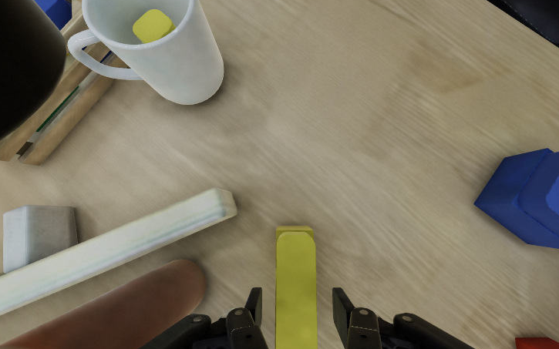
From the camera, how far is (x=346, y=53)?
244 millimetres

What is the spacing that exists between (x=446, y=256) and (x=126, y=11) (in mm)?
362

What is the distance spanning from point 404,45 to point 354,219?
204 mm

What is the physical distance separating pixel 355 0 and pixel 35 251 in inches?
15.64

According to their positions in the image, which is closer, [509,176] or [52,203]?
[509,176]

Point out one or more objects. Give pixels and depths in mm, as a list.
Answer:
- yellow toy brick (302,270): 155 mm
- white power strip (88,264): 168 mm

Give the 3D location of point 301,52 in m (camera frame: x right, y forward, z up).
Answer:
(0.025, 0.245, 0.138)

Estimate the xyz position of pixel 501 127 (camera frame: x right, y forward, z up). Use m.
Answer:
(0.237, 0.227, 0.050)

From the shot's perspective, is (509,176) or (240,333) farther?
(509,176)

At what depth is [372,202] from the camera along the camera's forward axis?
219mm

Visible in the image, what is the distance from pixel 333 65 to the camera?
24.2 centimetres

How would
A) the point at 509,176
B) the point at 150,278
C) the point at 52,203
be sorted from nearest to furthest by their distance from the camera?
1. the point at 150,278
2. the point at 509,176
3. the point at 52,203

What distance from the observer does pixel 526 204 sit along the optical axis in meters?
0.172

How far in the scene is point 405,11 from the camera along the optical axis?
0.819ft

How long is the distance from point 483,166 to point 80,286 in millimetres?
417

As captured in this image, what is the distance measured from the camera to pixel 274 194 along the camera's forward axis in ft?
0.730

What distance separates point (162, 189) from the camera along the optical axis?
0.742 feet

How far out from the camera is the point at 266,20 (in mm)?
252
